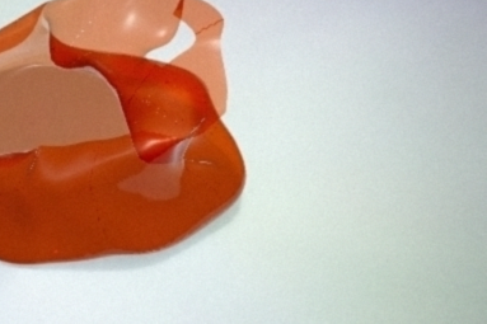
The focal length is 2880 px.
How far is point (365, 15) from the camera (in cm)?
226.5
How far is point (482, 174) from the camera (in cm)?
214.2
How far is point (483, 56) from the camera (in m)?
2.231
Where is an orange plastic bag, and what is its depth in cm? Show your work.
Position in the image: (107, 116)
Edges: (25, 14), (163, 250)
Apparent span = √((163 − 25)² + (250 − 14)²) = 273 px
True span ≈ 21.0 cm
Distance = focal length × true span ÷ apparent span = 2880 × 21.0 ÷ 273 = 221.5 cm
